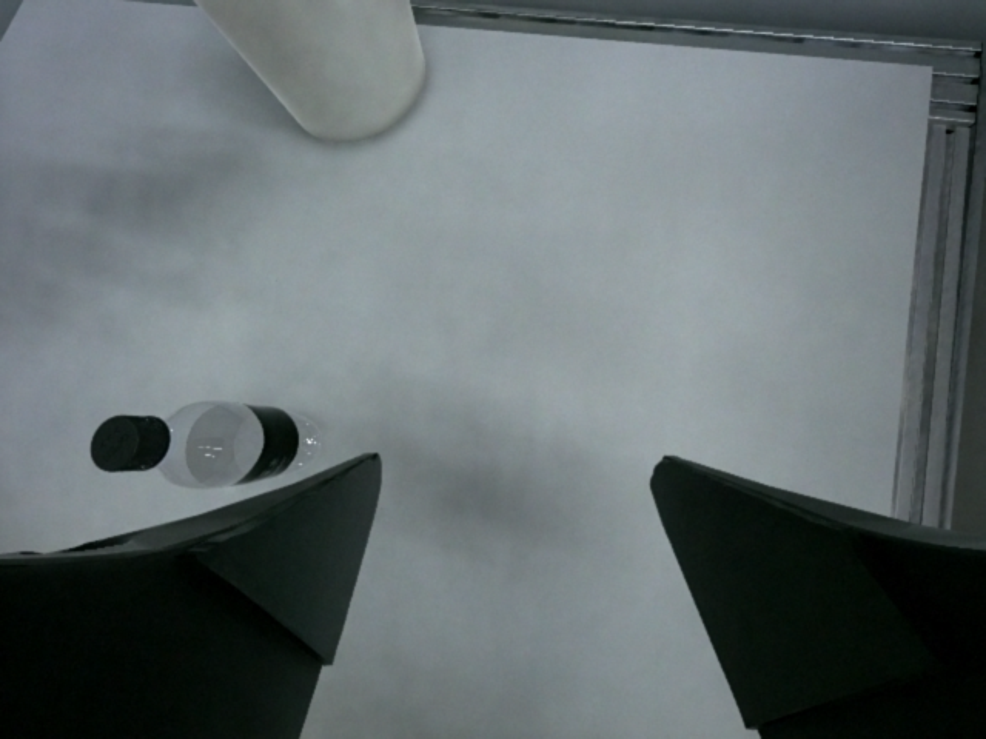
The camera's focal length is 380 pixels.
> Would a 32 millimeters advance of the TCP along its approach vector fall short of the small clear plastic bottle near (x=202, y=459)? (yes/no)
Yes.
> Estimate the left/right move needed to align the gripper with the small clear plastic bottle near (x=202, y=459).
Approximately 183 millimeters left.
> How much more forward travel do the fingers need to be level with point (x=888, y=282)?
Point (x=888, y=282): 212 millimeters.
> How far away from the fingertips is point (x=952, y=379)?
I'd put it at 448 millimeters.
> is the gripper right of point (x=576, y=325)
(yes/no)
No.
